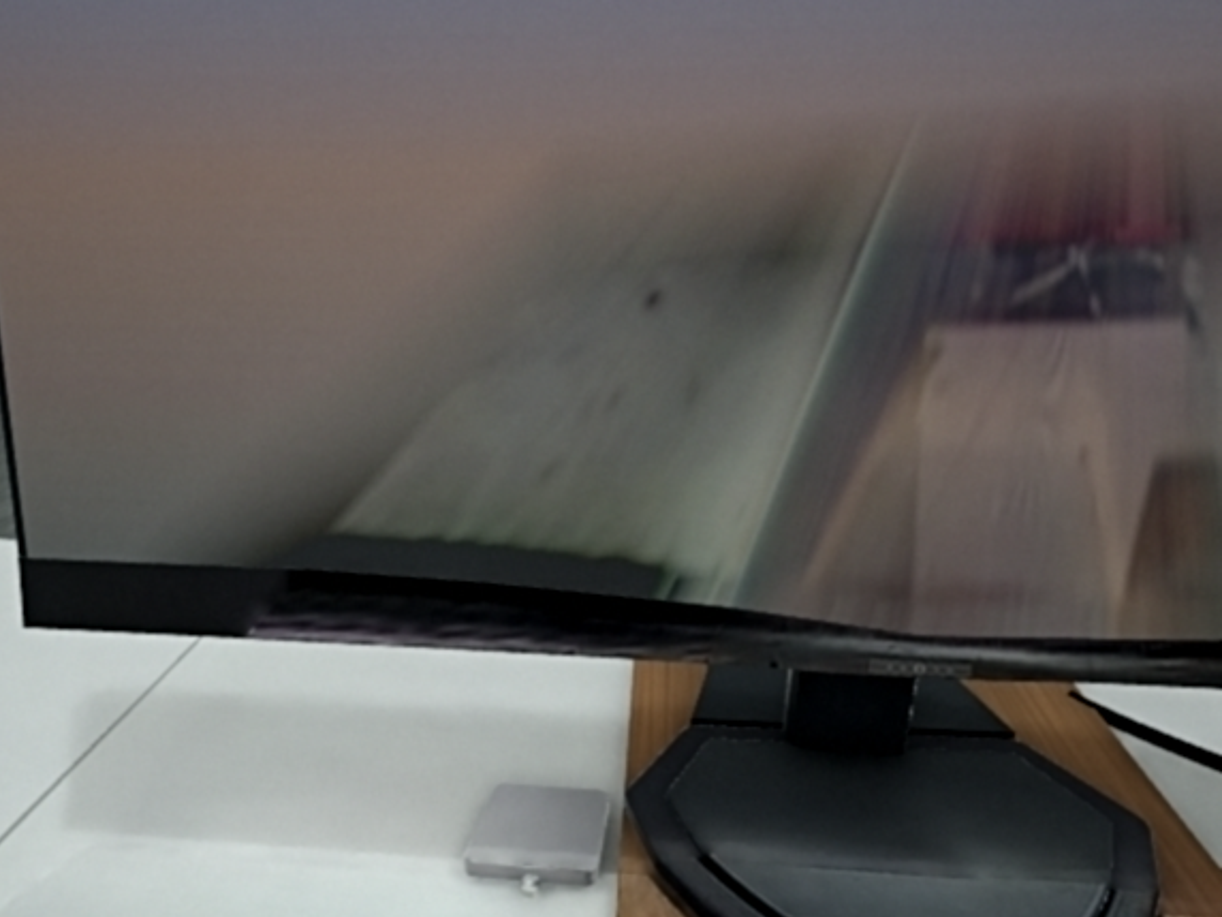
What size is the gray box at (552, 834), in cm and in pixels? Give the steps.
Physical size ≈ 5.6 cm
Opposite edges: (476, 828), (602, 838)
Size in pixels = √((602 − 476)² + (838 − 828)²) = 126 px
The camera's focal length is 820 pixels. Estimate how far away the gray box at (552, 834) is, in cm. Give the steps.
Depth = focal length × physical size ÷ size in pixels = 820 × 5.6 ÷ 126 = 36.4 cm
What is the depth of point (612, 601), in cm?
30.9
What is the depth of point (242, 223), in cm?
29.4
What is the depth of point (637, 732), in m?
0.426
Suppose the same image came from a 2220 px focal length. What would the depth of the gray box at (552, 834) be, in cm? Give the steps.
Depth = focal length × physical size ÷ size in pixels = 2220 × 5.6 ÷ 126 = 98.7 cm
